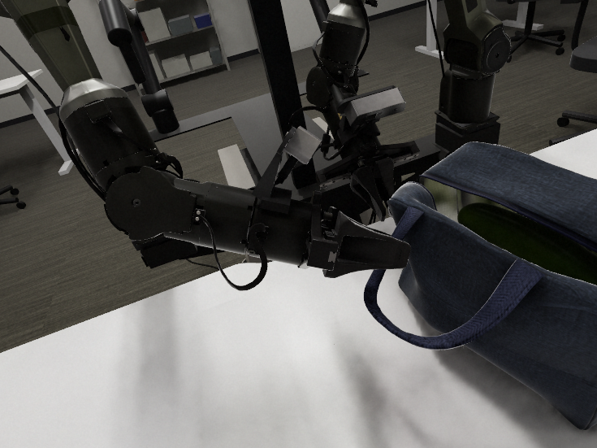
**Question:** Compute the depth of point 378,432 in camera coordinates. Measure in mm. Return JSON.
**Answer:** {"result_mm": 341}

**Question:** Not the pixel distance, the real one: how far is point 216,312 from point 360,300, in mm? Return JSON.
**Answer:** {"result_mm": 197}

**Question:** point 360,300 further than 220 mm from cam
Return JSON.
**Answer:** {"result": true}

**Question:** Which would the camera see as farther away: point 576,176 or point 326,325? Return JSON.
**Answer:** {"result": "point 326,325"}

